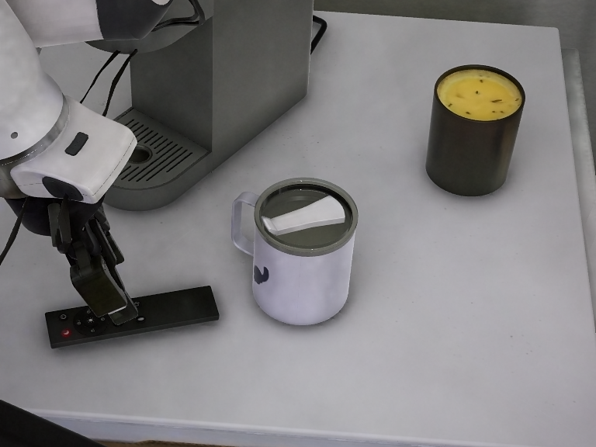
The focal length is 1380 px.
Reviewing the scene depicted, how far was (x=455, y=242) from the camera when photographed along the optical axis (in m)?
1.326

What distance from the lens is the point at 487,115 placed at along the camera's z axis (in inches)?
51.83

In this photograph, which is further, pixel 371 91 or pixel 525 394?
pixel 371 91

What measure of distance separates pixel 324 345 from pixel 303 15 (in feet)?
1.157

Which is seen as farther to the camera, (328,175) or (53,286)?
(328,175)

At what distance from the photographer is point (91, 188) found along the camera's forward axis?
1.002 metres

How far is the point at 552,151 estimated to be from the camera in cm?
142.5

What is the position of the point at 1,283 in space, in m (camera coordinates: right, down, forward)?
(-0.272, 0.055, 1.265)

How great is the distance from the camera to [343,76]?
1499 millimetres

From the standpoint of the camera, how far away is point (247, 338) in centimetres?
123.0

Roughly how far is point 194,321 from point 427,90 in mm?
420

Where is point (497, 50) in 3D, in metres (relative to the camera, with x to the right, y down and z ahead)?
(0.223, -0.194, 1.543)

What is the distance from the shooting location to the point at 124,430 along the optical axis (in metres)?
1.175

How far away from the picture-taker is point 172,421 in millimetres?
1163

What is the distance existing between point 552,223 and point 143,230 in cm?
40.0

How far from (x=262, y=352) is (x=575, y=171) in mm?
404

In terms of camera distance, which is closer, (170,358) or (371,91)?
(170,358)
